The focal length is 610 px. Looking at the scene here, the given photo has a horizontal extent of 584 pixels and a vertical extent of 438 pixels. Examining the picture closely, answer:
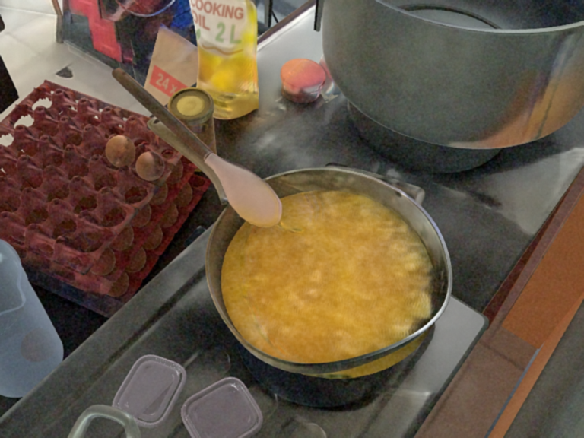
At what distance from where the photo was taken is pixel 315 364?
62.8 cm

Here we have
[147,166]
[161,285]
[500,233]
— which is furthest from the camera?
[500,233]

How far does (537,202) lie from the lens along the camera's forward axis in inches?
41.29

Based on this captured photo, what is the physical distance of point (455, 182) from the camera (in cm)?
107.4

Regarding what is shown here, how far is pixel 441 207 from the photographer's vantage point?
3.412ft

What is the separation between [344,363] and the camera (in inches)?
24.70

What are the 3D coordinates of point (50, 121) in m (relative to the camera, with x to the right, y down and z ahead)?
(-0.384, -0.156, 0.965)

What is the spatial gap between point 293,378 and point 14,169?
0.562m

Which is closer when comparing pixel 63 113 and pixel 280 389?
pixel 280 389

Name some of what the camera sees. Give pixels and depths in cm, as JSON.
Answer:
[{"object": "spatula", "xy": [256, 207], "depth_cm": 75.7}, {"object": "clear lid", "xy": [231, 397], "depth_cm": 72.4}, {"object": "frying pan", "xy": [347, 178], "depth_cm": 80.7}, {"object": "red egg tray", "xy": [19, 216], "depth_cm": 85.2}]

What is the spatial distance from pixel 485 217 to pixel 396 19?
1.309ft

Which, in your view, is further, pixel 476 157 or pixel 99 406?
pixel 476 157

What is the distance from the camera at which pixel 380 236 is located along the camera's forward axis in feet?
2.542

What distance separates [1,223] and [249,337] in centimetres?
39.6

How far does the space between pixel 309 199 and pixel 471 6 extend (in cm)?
60.1

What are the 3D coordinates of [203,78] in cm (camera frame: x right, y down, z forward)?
(-15.9, -25.1, 108.6)

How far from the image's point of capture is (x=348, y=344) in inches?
26.97

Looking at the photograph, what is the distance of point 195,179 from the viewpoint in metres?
1.049
